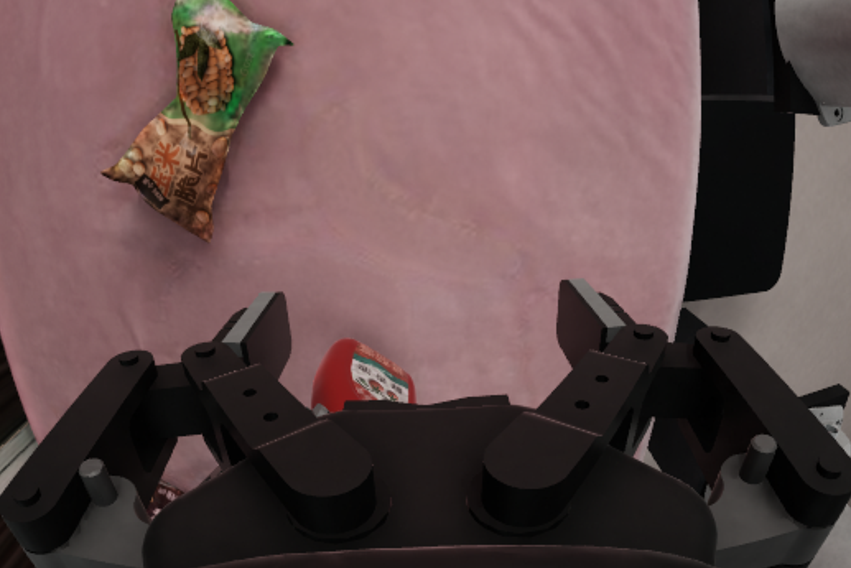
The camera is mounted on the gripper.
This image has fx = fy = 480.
From the tips of the fingers, how far forward along the approach axis is the surface at (613,213)? Reply in plain English.
Answer: 23.1 centimeters from the fingertips.
Could you work out how far sideways the hand needs to shift to line up with the surface at (613,213)? Reply in plain English.
Answer: Just about 16.4 centimeters right.
side-to-side offset of the surface at (469,23) from fingertips
Reply in plain English.
Answer: Maybe 3.9 centimeters right.
how far is the surface at (469,23) off the gripper line vertically in the hand cam
Reply in plain English.
Answer: About 12.8 centimeters up.
After a 10 centimeters push forward along its pointing axis, is the end effector still shy of the surface at (469,23)? Return a boolean.
Answer: True
